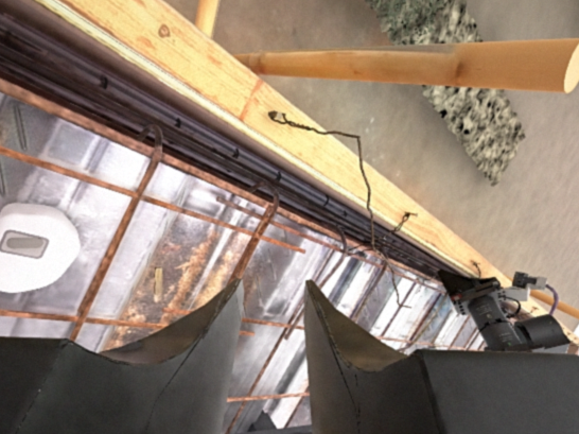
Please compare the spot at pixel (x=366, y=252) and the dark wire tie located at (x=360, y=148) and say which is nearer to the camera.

The dark wire tie located at (x=360, y=148)

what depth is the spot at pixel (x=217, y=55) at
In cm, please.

25.6 cm

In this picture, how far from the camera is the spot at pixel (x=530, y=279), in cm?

66.0 cm

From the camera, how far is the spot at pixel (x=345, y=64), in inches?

27.4 in

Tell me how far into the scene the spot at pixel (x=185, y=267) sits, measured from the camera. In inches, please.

18.6 in

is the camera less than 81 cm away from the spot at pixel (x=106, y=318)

Yes

